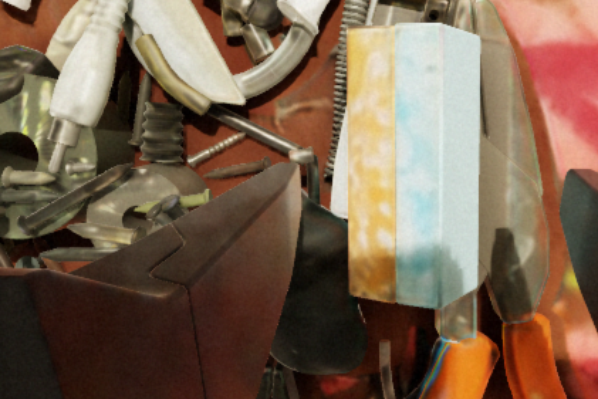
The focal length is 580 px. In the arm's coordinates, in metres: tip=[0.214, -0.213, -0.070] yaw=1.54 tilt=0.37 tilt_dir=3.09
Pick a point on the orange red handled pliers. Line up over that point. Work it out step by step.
Orange red handled pliers: pixel (458, 375)
Where the gripper would land: (423, 183)
Gap right in the picture ≈ 0.012 m
Gap up in the picture ≈ -0.055 m
Picture right, in the arm's axes = (cos(yaw), sin(yaw)) = (cos(1.54), sin(1.54)) = (0.031, 1.000)
Picture up, in the arm's axes = (-sin(yaw), cos(yaw)) = (-1.000, 0.031)
Move = gap right × picture right + gap up × picture up = 0.012 × (0.031, 1.000) + (-0.055) × (-1.000, 0.031) = (0.055, 0.010) m
Target = tip + move = (0.214, -0.213) + (0.055, 0.010) = (0.269, -0.203) m
Length of the move = √(0.055² + 0.010²) = 0.056 m
Lined up already (within 0.02 m)? 0.056 ≥ 0.02, so no
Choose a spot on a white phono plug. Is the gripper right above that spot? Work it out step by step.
White phono plug: pixel (97, 61)
Where the gripper would land: (423, 183)
Gap right in the picture ≈ -0.079 m
Gap up in the picture ≈ 0.027 m
Picture right, in the arm's axes = (cos(yaw), sin(yaw)) = (cos(1.54), sin(1.54)) = (0.031, 1.000)
Picture up, in the arm's axes = (-sin(yaw), cos(yaw)) = (-1.000, 0.031)
Move = gap right × picture right + gap up × picture up = -0.079 × (0.031, 1.000) + 0.027 × (-1.000, 0.031) = (-0.029, -0.078) m
Target = tip + move = (0.214, -0.213) + (-0.029, -0.078) = (0.185, -0.291) m
Length of the move = √((-0.029)² + (-0.078)²) = 0.083 m
Lined up (within 0.02 m)? 0.083 ≥ 0.02, so no
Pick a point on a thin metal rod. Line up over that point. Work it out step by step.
Thin metal rod: pixel (256, 131)
Where the gripper would land: (423, 183)
Gap right in the picture ≈ -0.044 m
Gap up in the picture ≈ 0.010 m
Picture right, in the arm's axes = (cos(yaw), sin(yaw)) = (cos(1.54), sin(1.54)) = (0.031, 1.000)
Picture up, in the arm's axes = (-sin(yaw), cos(yaw)) = (-1.000, 0.031)
Move = gap right × picture right + gap up × picture up = -0.044 × (0.031, 1.000) + 0.010 × (-1.000, 0.031) = (-0.011, -0.044) m
Target = tip + move = (0.214, -0.213) + (-0.011, -0.044) = (0.203, -0.257) m
Length of the move = √((-0.011)² + (-0.044)²) = 0.045 m
Lined up already (within 0.02 m)? 0.045 ≥ 0.02, so no
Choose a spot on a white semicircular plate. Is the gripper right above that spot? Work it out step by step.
White semicircular plate: pixel (189, 39)
Where the gripper would land: (423, 183)
Gap right in the picture ≈ -0.060 m
Gap up in the picture ≈ 0.034 m
Picture right, in the arm's axes = (cos(yaw), sin(yaw)) = (cos(1.54), sin(1.54)) = (0.031, 1.000)
Picture up, in the arm's axes = (-sin(yaw), cos(yaw)) = (-1.000, 0.031)
Move = gap right × picture right + gap up × picture up = -0.060 × (0.031, 1.000) + 0.034 × (-1.000, 0.031) = (-0.036, -0.059) m
Target = tip + move = (0.214, -0.213) + (-0.036, -0.059) = (0.178, -0.272) m
Length of the move = √((-0.036)² + (-0.059)²) = 0.069 m
Lined up (within 0.02 m)? 0.069 ≥ 0.02, so no
